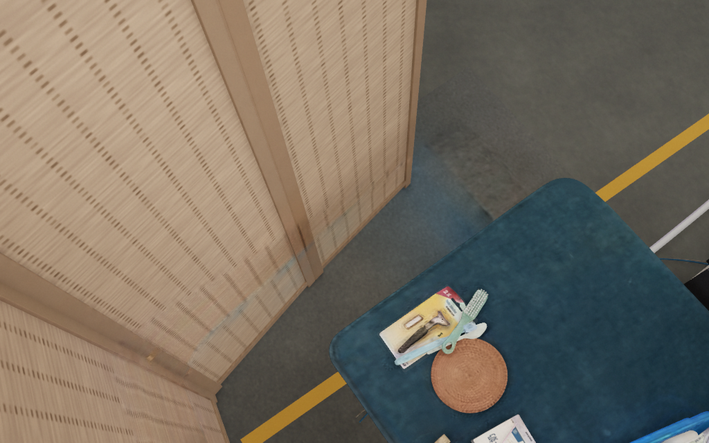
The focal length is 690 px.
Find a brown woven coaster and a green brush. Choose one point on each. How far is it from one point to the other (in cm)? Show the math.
Brown woven coaster: at (478, 374), depth: about 144.2 cm
Green brush: at (468, 317), depth: about 147.5 cm
Difference in the image plane: about 11.5 cm
Depth difference = 147.5 - 144.2 = 3.3 cm
Total distance = sqrt(difference in the image plane^2 + depth difference^2) = sqrt(11.5^2 + 3.3^2) = 12.0 cm
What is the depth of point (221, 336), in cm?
194.5
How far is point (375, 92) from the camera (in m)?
1.66
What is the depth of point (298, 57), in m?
1.26
